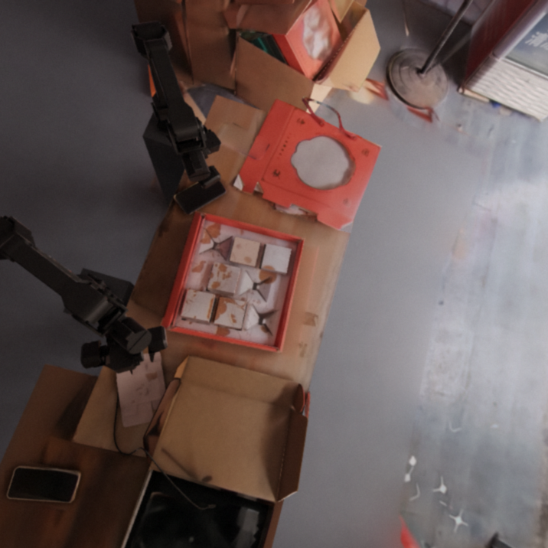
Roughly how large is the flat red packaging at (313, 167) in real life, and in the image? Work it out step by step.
Actual size ≈ 43.1 cm
Edge pixels: (254, 143), (365, 188)
Apparent size = √((365 − 254)² + (188 − 143)²) = 120 px
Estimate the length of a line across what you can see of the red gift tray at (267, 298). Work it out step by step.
Actual size ≈ 38.3 cm
Edge pixels: (220, 341), (247, 223)
Apparent size = √((247 − 220)² + (341 − 223)²) = 121 px
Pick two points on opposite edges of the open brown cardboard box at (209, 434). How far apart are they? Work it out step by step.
Actual size ≈ 44.0 cm
Edge pixels: (156, 409), (299, 477)
Apparent size = √((299 − 156)² + (477 − 409)²) = 158 px
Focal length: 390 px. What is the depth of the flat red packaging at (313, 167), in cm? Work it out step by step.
Distance = focal length × actual size ÷ apparent size = 390 × 43.1 ÷ 120 = 140.1 cm
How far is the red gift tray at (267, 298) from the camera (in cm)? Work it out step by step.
Distance = focal length × actual size ÷ apparent size = 390 × 38.3 ÷ 121 = 123.4 cm
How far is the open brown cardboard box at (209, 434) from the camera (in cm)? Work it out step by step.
Distance = focal length × actual size ÷ apparent size = 390 × 44.0 ÷ 158 = 108.6 cm
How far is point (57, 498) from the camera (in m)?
1.03
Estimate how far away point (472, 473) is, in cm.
207.7
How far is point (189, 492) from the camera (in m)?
1.07
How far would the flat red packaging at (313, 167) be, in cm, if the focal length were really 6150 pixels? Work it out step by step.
Distance = focal length × actual size ÷ apparent size = 6150 × 43.1 ÷ 120 = 2208.9 cm
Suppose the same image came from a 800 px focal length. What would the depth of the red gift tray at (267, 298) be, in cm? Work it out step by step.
Distance = focal length × actual size ÷ apparent size = 800 × 38.3 ÷ 121 = 253.2 cm
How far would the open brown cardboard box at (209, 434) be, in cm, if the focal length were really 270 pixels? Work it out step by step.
Distance = focal length × actual size ÷ apparent size = 270 × 44.0 ÷ 158 = 75.2 cm
